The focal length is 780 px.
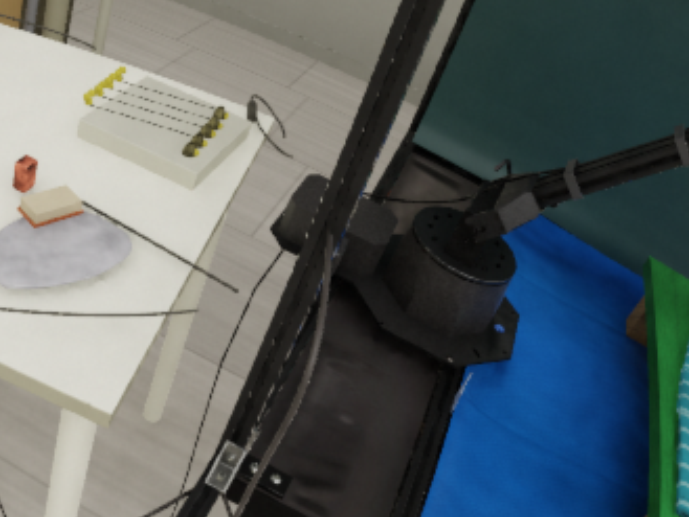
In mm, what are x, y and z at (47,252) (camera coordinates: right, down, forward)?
(-305, -9, 762)

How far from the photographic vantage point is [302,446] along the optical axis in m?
0.686

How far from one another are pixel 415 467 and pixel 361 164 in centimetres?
34.6

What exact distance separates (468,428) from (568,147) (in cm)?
55.6

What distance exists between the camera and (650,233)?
1.170 m

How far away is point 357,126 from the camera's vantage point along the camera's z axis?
0.436 metres

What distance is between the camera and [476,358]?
81.1 cm

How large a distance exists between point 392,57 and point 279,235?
1.499 feet

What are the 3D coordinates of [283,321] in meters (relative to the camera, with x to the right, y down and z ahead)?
(-0.041, 0.043, 0.529)

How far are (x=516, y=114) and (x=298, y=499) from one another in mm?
730

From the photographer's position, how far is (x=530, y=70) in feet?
3.664

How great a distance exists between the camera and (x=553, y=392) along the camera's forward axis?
2.898ft

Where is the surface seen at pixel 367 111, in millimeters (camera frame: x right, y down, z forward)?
(14, -81, 430)

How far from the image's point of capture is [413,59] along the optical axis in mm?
407

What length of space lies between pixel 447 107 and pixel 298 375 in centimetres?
58.3

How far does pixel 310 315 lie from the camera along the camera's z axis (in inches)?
31.78

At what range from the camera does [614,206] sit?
1170mm
